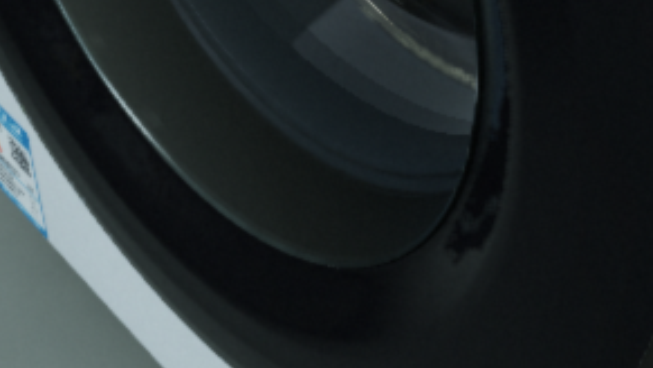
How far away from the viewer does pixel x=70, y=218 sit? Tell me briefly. The camera sees pixel x=70, y=218 at a depth of 85.6 cm.
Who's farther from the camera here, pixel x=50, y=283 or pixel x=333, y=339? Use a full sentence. Seen from the camera, of pixel x=50, y=283 and pixel x=333, y=339 the further one is pixel x=50, y=283.
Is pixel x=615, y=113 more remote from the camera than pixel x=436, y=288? No.
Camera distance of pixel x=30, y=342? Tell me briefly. The camera depth at pixel x=30, y=342 is 91.6 cm.
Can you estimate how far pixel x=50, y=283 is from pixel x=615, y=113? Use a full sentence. Pixel x=50, y=283 lies at a distance from pixel x=615, y=113 of about 66.9 cm.
